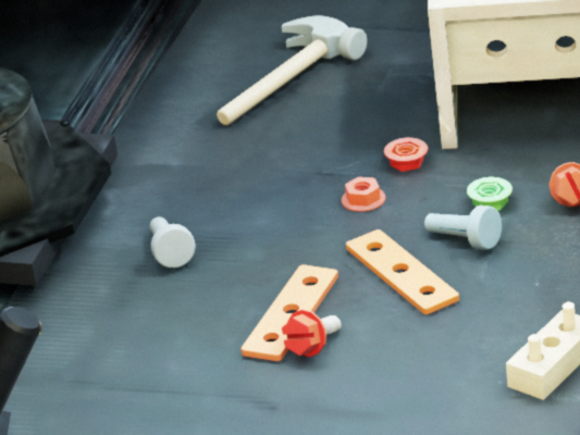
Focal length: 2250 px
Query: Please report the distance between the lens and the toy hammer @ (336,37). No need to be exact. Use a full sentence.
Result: The photo places the toy hammer @ (336,37) at a depth of 1.9 meters.
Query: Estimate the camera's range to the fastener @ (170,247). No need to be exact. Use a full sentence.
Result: The fastener @ (170,247) sits 1.7 meters from the camera.
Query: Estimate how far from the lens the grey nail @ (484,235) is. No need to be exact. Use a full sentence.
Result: From the viewpoint of this photo, the grey nail @ (484,235) is 1.7 meters away.
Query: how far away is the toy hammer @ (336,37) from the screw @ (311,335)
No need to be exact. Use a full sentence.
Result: Measured point to point, the screw @ (311,335) and the toy hammer @ (336,37) are 0.4 meters apart.
